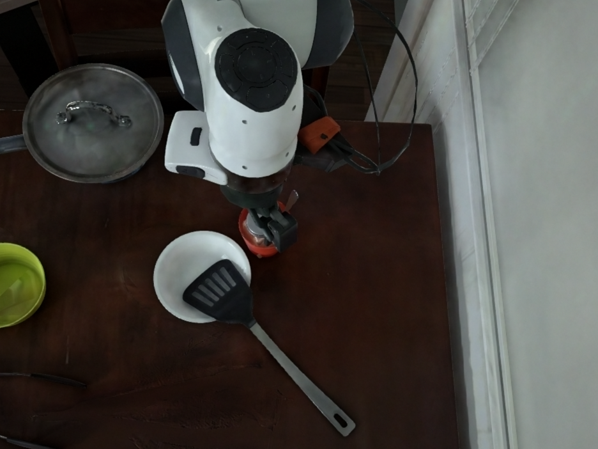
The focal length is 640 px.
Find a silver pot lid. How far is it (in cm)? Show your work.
Pixel: (77, 135)
Endpoints: (22, 123), (164, 123)
Size in pixels = 164 - 22 = 142 px
Actual size ≈ 19.4 cm
Depth = focal length × actual size / size in pixels = 640 × 19.4 / 142 = 87.4 cm
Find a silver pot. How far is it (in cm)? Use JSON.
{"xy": [11, 144], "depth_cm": 89.4}
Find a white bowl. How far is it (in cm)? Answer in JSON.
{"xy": [182, 273], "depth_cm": 95.8}
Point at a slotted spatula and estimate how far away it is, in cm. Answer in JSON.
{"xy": [227, 310], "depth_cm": 90.3}
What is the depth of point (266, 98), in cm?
52.3
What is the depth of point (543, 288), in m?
0.75
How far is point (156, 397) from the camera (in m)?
0.90
